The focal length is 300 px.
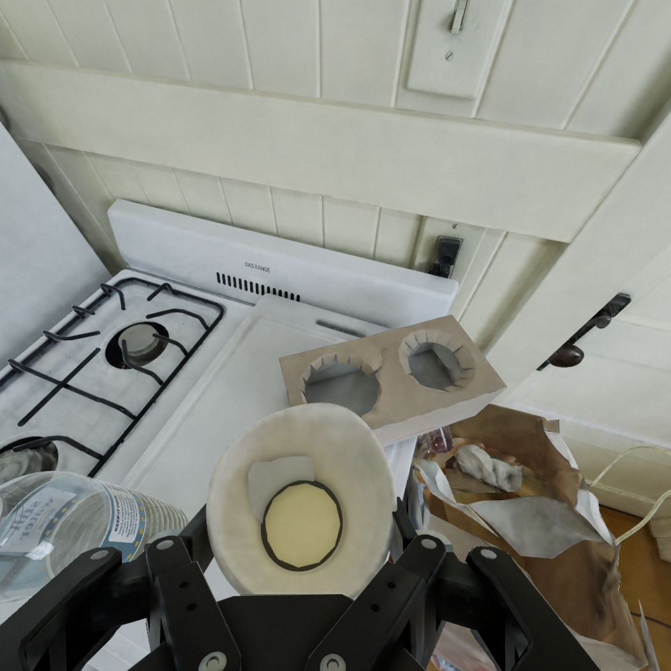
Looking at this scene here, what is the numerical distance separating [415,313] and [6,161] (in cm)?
62.8

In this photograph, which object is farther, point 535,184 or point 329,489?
point 535,184

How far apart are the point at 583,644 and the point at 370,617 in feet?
1.329

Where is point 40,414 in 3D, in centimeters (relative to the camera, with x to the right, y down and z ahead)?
(-43.1, 11.8, 42.5)

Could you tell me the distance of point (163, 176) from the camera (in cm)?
50.0

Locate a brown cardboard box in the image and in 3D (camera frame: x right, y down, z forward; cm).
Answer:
(422,367), at (11.9, 4.6, 41.5)

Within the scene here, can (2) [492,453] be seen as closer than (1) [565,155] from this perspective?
No

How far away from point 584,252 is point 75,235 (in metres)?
0.790

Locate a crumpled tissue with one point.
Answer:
(496, 468)

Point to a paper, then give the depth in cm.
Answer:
[553,518], 43.3 cm

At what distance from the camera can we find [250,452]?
161mm

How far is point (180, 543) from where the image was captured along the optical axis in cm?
10.3

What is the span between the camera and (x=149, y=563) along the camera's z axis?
9.3cm

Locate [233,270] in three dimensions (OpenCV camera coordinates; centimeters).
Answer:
(-17.2, -10.6, 51.3)

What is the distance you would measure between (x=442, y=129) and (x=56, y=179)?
27.26 inches

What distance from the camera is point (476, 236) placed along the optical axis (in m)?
0.407

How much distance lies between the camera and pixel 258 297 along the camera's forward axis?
52.5 cm

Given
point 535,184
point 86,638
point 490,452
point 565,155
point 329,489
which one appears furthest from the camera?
point 490,452

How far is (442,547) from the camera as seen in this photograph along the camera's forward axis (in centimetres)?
10.2

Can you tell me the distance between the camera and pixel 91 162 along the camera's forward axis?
0.528 metres
